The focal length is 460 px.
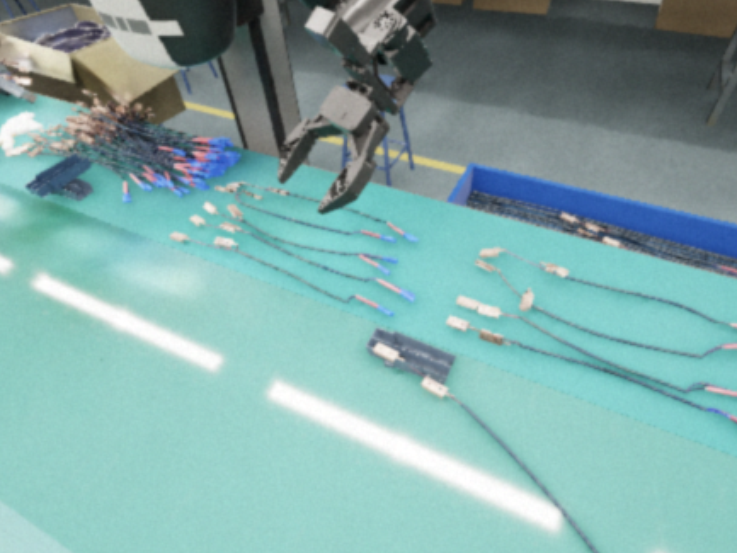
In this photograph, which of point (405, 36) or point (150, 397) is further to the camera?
point (150, 397)

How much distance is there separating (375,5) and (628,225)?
0.922 m

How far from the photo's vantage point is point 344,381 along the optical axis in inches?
27.57

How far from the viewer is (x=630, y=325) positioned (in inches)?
28.72

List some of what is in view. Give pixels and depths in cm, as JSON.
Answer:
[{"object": "blue crate", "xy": [720, 233], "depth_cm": 109.6}, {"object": "black cable", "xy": [548, 267], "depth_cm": 78.3}, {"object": "black housing", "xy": [72, 167], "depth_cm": 105.0}]

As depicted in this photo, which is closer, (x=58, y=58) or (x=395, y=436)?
(x=395, y=436)

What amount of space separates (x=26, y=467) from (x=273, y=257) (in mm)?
475

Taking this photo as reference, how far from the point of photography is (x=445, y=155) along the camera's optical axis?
94.84 inches

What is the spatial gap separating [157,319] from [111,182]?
0.467 meters

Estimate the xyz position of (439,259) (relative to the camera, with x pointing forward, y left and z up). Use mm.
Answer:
(857, -135, 32)

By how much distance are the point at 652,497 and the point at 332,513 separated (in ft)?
1.306

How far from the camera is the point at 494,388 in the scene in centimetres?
67.5

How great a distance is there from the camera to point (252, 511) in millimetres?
587

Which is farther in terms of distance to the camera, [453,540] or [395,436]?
[395,436]

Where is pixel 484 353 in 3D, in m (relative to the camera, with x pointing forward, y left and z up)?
(0.715, -0.182, -0.120)

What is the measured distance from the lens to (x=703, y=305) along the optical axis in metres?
0.746

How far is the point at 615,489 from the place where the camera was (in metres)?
0.571

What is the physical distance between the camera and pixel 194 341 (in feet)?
2.529
